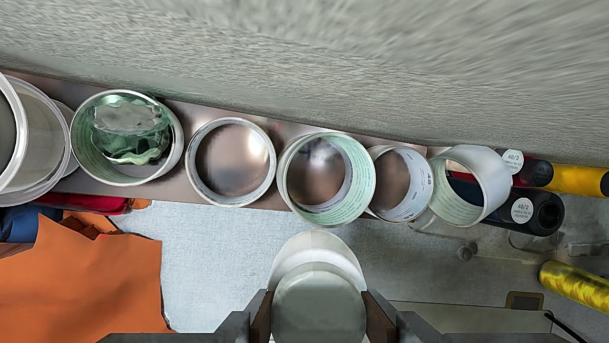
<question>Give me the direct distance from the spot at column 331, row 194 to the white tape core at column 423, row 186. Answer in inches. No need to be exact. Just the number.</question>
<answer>4</answer>
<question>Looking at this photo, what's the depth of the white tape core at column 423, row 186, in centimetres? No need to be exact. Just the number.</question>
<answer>35</answer>
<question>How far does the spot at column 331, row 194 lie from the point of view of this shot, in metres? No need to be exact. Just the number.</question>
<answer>0.36</answer>
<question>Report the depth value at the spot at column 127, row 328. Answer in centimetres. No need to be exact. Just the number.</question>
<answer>37</answer>
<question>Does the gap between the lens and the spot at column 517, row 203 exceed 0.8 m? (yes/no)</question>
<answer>No</answer>
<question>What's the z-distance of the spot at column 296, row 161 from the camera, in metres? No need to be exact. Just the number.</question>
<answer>0.35</answer>
